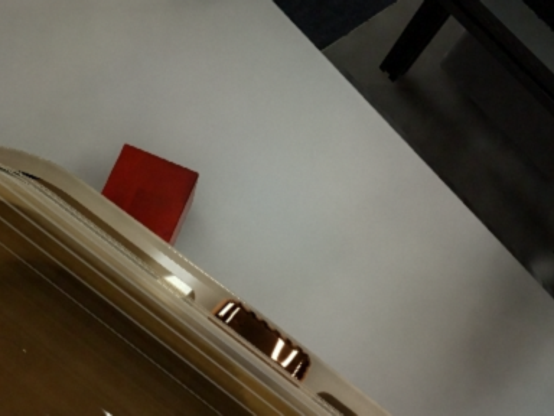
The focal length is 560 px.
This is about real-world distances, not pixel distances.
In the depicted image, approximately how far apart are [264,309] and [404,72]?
534mm

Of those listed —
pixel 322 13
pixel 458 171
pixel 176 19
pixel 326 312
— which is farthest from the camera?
pixel 322 13

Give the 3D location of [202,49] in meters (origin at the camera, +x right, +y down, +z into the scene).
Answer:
(-0.058, -0.123, 0.432)

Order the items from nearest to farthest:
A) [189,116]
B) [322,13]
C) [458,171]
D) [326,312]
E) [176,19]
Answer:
[326,312] → [189,116] → [176,19] → [458,171] → [322,13]

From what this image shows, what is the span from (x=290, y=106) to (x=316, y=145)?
0.037m

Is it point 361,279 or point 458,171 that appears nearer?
point 361,279

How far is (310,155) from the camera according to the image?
16.56 inches

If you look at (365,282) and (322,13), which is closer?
(365,282)

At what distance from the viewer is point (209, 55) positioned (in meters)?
0.432

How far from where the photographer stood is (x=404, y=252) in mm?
410

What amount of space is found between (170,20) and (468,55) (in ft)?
1.583

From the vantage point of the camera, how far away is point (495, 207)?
76.4 centimetres

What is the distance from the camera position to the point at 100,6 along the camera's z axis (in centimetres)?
42.5

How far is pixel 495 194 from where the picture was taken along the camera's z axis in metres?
0.772

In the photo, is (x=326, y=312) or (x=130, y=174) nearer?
(x=130, y=174)

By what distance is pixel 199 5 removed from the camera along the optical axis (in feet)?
1.462

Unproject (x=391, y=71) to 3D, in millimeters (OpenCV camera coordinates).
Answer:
(160, -191, 795)

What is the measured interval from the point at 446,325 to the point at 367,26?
54.9cm

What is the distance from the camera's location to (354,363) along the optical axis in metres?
0.374

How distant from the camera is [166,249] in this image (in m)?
0.232

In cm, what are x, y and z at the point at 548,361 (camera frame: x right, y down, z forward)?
(19.1, 10.8, 40.6)

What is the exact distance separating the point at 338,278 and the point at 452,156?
44.8 cm

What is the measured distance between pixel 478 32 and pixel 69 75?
320mm
